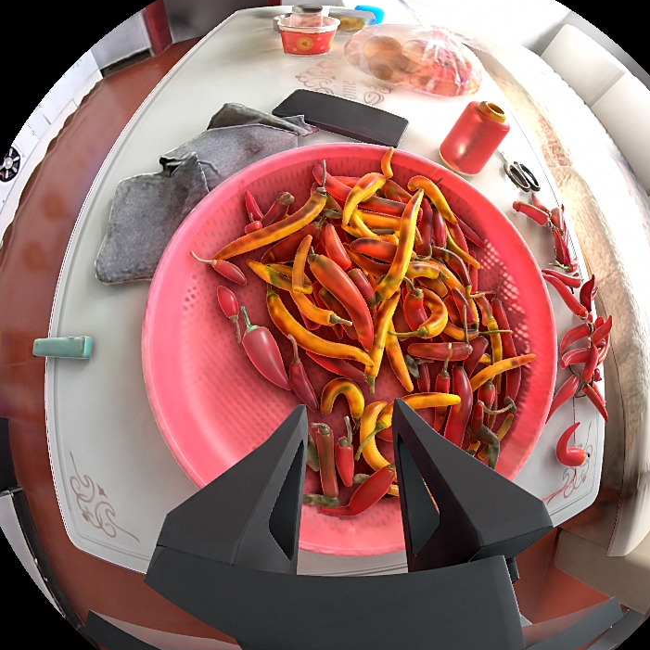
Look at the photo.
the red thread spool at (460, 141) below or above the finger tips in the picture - Above
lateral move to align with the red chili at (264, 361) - Left 6 cm
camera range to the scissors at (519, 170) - 31 cm
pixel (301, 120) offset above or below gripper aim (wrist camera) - Up 19 cm
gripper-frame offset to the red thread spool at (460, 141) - Right 13 cm; up 16 cm; forward 24 cm
